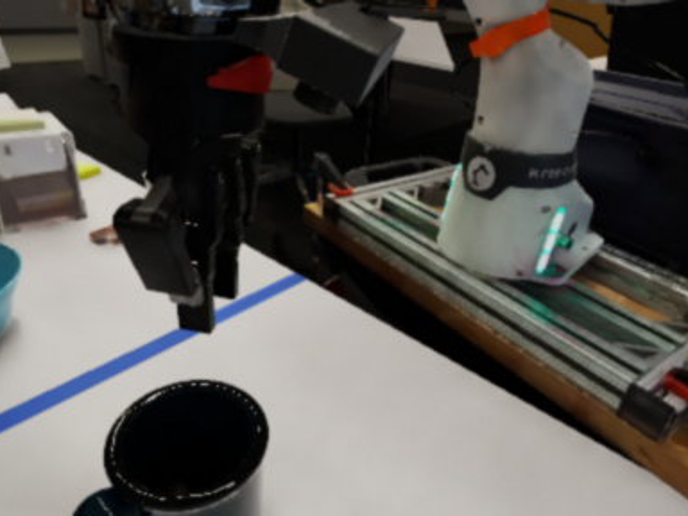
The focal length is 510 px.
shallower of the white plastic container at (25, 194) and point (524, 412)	point (524, 412)
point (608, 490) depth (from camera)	43 cm
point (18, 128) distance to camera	69 cm
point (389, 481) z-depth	42 cm
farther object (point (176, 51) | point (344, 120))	point (344, 120)
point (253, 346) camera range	55 cm
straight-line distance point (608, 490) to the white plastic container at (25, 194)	79 cm
